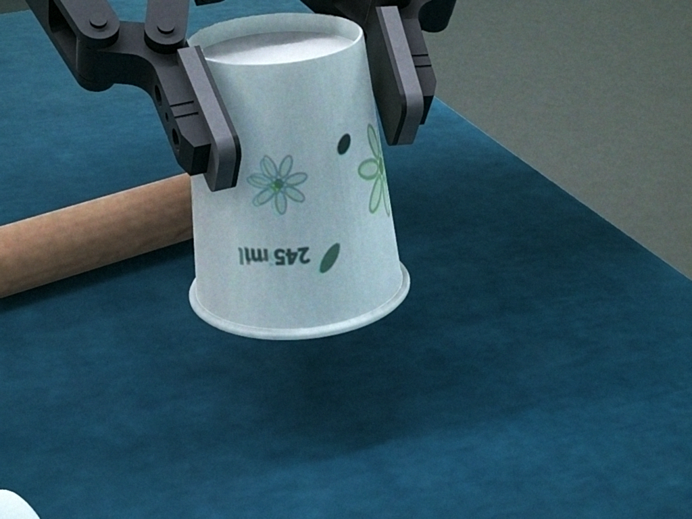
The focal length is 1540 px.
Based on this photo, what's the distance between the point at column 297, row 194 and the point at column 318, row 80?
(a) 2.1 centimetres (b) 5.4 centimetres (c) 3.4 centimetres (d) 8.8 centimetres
c
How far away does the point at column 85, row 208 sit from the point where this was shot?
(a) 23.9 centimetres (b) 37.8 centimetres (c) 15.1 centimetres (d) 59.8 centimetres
d
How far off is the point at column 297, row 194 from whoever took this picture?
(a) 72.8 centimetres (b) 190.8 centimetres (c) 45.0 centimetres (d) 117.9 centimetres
c
